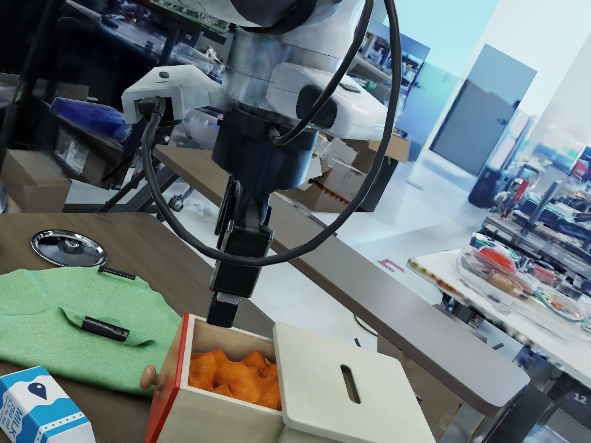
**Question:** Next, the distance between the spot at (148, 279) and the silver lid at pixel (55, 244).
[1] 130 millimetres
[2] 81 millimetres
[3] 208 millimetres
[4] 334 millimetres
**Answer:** 1

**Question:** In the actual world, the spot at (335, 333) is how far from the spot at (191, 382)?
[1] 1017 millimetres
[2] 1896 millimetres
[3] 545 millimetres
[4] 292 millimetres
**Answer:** 2

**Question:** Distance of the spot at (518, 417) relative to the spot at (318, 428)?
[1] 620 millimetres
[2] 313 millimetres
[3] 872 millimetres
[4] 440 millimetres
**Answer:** 2

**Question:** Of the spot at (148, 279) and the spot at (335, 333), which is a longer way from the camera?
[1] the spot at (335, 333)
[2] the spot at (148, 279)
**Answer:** 1

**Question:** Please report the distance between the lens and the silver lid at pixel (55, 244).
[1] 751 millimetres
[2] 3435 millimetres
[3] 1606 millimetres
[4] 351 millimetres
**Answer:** 1

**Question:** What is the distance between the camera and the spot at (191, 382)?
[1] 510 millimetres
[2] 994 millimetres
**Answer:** 1

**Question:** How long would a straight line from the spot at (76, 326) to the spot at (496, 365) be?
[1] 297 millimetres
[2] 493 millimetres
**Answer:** 2

